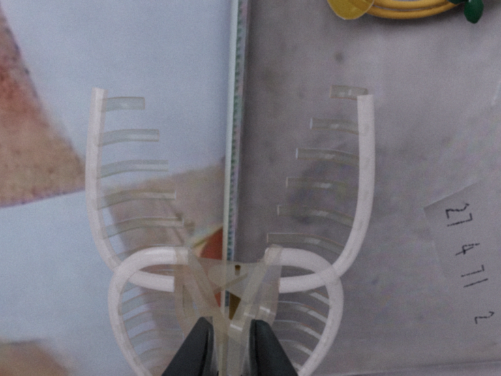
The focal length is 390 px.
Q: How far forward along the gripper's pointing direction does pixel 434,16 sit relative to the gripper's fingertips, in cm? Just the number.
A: 5.2
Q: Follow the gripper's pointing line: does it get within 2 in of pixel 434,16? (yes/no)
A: No
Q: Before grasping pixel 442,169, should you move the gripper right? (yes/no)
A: Yes
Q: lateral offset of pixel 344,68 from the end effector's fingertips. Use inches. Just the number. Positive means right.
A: 1.3
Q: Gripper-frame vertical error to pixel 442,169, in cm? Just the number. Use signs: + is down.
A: -2.4
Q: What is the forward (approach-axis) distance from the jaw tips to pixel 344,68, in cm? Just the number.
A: 4.9
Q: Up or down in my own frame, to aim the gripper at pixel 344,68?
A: up
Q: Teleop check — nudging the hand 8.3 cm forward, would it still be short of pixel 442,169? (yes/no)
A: No
